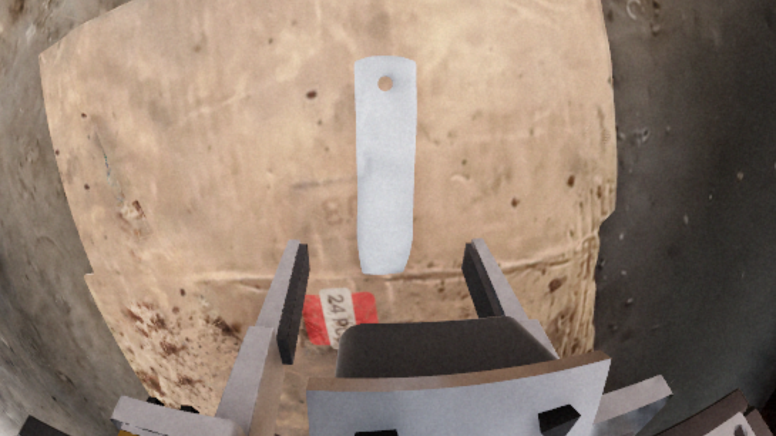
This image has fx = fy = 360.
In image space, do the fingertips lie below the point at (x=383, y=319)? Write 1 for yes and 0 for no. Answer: 0
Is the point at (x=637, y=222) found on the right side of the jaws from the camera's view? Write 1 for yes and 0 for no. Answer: 1
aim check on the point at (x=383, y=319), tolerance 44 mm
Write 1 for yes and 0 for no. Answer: 0
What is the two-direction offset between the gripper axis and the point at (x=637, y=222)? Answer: 191 mm to the right, 37 mm down
